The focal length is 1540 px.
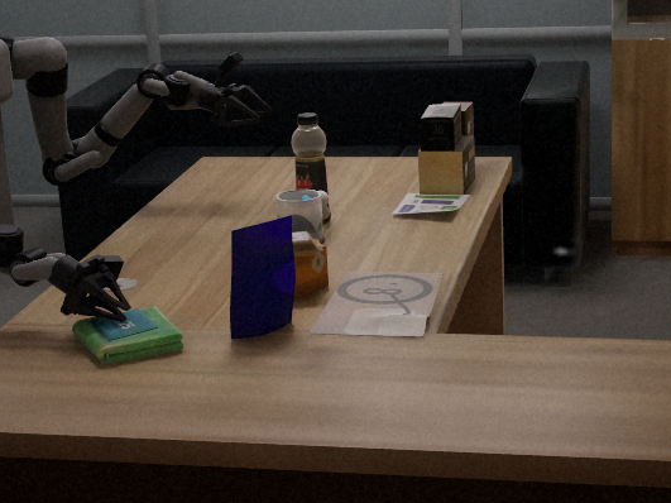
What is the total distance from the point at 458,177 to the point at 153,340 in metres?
1.041

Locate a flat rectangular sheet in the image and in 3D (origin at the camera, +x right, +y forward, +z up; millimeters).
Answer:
[382,292], at (83, 2739, -73)

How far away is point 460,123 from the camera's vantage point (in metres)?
3.409

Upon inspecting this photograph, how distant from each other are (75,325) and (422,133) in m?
1.026

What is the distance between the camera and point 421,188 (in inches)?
131.77

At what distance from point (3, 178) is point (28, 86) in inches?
8.29

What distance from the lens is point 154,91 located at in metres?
3.258

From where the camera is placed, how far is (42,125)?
3.280 meters

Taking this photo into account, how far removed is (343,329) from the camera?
2.570 m

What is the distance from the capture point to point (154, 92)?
3.262m

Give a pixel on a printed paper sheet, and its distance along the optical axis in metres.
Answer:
(437, 206), 3.248 metres

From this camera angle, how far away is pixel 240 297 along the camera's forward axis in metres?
2.530

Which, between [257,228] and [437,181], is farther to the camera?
[437,181]

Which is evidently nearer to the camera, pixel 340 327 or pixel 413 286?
pixel 340 327

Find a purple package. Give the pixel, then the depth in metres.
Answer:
(273, 273), 2.549 metres

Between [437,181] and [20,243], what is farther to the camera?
[437,181]

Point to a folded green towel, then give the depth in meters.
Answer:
(140, 343), 2.488 meters

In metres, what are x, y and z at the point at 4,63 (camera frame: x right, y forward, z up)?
(-0.668, 3.099, 0.379)

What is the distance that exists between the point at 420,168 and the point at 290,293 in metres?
0.830

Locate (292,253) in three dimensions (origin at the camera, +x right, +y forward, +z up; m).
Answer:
(-0.072, 2.563, -0.003)

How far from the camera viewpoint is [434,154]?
3.316m
